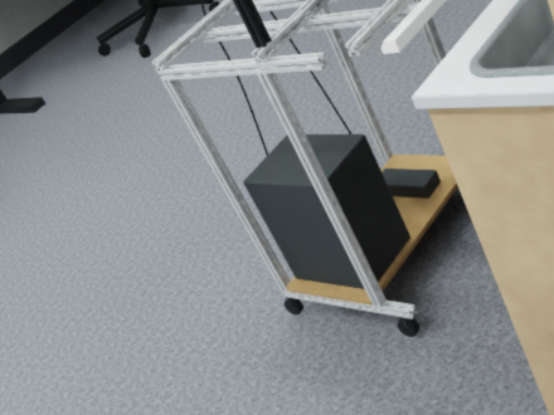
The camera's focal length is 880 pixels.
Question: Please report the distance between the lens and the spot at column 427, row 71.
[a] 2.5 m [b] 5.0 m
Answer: a

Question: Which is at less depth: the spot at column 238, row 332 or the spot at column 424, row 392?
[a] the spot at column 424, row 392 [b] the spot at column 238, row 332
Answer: a

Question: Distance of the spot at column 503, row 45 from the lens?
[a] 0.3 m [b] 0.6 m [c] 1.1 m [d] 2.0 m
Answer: c

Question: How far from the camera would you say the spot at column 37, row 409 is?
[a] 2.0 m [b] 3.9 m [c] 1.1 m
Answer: a

